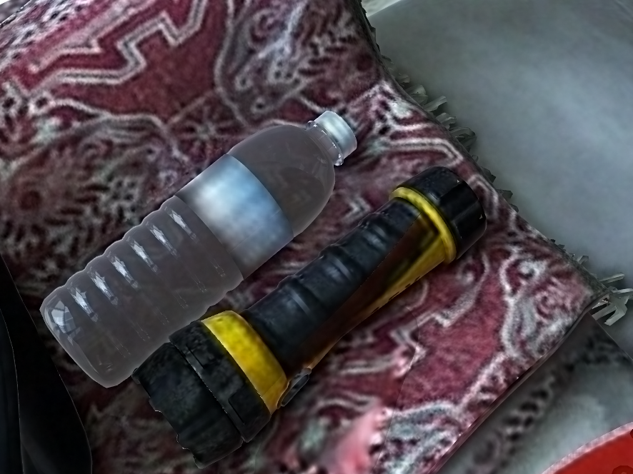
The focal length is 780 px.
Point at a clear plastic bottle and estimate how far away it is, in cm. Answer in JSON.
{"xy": [86, 322], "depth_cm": 39.4}
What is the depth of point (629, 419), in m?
0.428
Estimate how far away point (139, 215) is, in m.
0.448
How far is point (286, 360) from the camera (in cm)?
39.5
